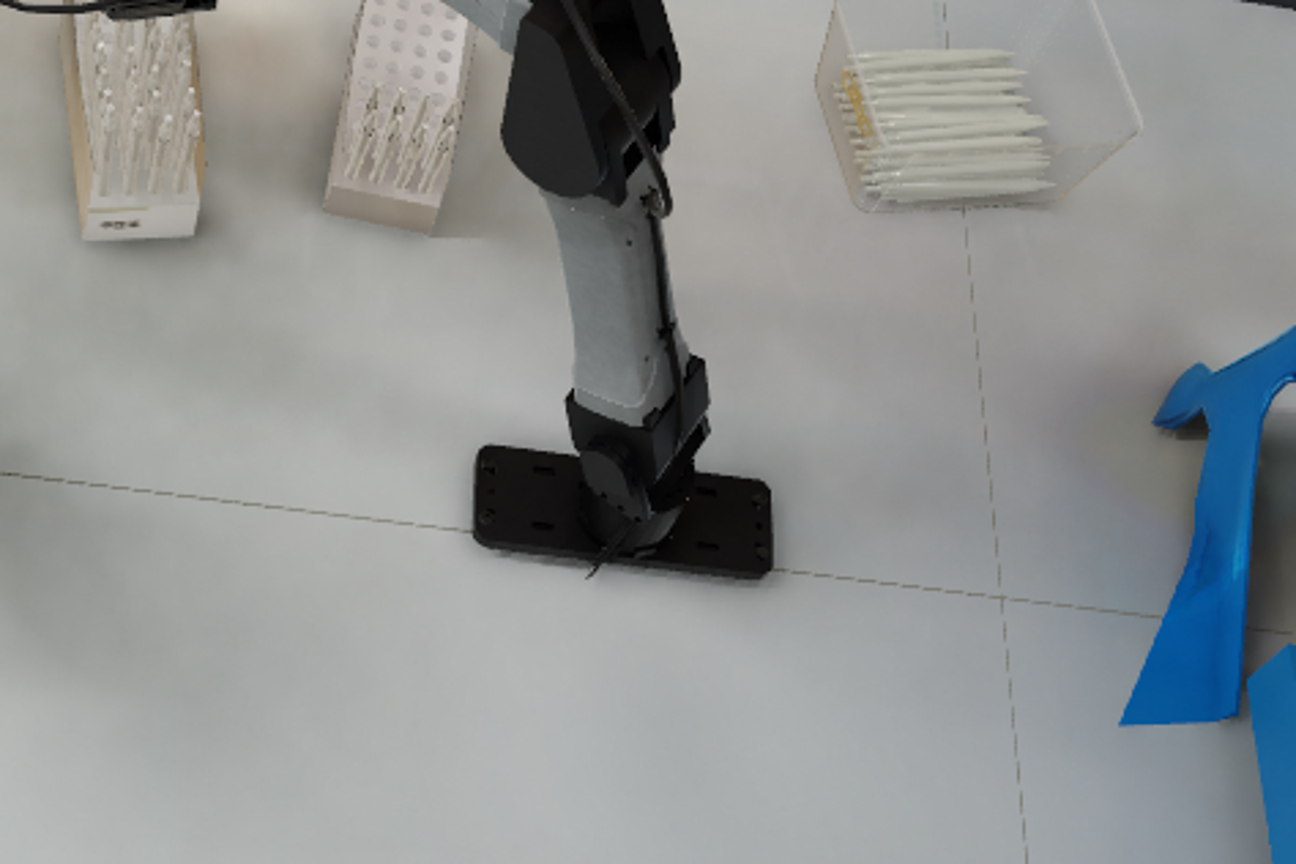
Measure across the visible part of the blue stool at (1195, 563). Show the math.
Physical size ~ 25.3 cm
Endpoints: (1168, 724), (1230, 364)
Apparent size = sqrt((1230 - 1168)**2 + (724 - 364)**2) = 365 px
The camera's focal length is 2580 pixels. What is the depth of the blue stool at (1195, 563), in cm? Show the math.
Distance = focal length * physical size / apparent size = 2580 * 25.3 / 365 = 178.8 cm
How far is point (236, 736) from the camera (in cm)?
157.2
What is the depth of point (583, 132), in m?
1.37
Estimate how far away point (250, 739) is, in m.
1.57
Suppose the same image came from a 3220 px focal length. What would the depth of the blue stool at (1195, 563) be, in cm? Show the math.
Distance = focal length * physical size / apparent size = 3220 * 25.3 / 365 = 223.2 cm
